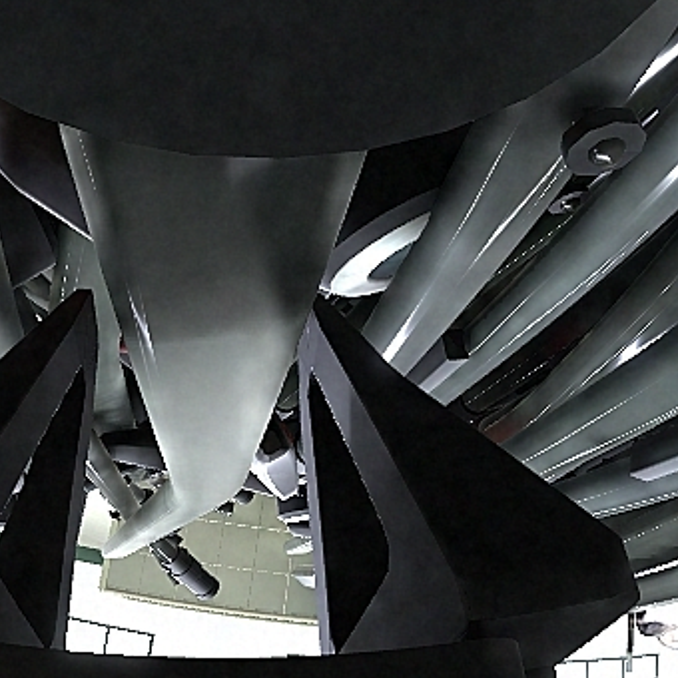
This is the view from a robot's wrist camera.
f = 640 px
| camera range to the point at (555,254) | 16.2cm. |
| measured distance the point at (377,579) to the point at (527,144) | 7.2cm. |
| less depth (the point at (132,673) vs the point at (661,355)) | The point at (132,673). |
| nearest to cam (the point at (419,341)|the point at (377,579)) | The point at (377,579). |
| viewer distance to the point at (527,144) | 8.9cm. |
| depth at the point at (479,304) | 33.3cm. |
